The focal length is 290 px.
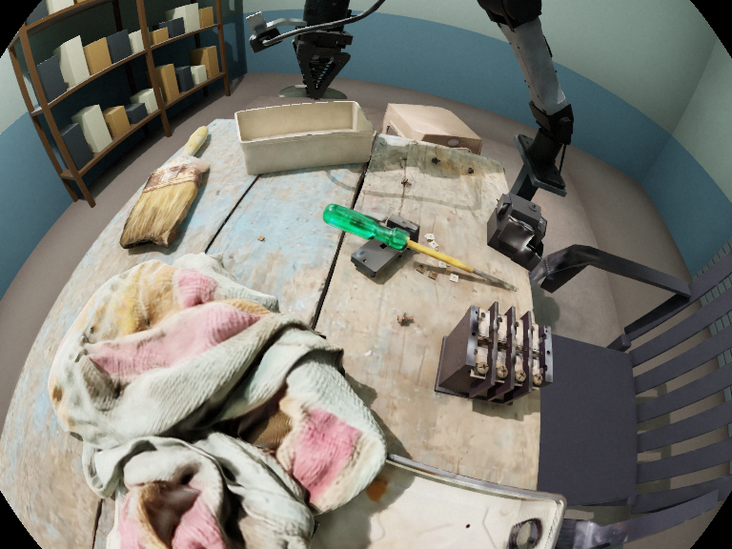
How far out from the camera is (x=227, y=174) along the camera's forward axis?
0.399 metres

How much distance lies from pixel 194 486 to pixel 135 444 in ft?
0.170

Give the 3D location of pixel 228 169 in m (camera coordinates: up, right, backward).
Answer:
(0.167, -0.218, -0.408)

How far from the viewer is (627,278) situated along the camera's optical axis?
1.321 meters

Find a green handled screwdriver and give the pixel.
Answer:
(337, 219)

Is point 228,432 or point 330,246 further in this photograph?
point 330,246

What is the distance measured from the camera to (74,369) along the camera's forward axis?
0.126 metres

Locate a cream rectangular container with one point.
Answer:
[346,122]

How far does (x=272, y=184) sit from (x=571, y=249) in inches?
21.42

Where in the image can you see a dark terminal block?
[513,357]

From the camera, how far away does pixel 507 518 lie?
170 mm

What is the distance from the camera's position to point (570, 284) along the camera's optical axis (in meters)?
1.235

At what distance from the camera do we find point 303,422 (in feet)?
0.474

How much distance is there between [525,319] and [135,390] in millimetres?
298

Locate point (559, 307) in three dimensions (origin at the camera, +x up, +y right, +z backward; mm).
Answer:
(-152, 892, -1146)

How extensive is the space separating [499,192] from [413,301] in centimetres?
27.5

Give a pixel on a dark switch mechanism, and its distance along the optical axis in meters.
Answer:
[513,224], 0.311 meters

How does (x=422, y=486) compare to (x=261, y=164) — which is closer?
(x=422, y=486)

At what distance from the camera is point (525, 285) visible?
325 millimetres

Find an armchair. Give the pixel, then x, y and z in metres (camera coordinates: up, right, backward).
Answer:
[602, 458], at (-0.400, 0.513, -0.395)

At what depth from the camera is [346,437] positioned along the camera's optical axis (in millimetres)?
146

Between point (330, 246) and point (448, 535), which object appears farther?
point (330, 246)

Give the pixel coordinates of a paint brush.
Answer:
[177, 186]
